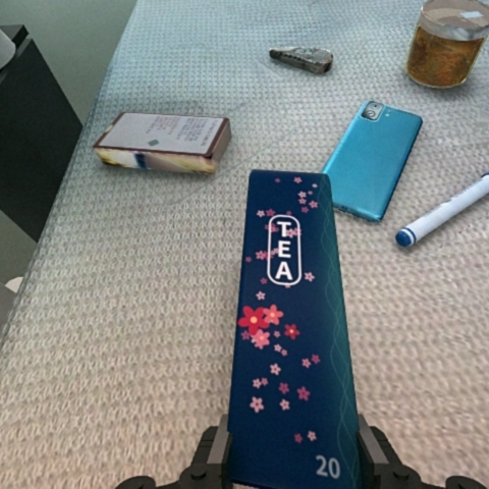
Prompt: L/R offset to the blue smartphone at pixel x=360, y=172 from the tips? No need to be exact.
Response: 7 centimetres to the right.

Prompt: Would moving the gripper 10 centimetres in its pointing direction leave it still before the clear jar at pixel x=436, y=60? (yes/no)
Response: Yes.

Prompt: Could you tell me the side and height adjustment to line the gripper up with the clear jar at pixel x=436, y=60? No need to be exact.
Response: 18 centimetres to the right / 30 centimetres up.

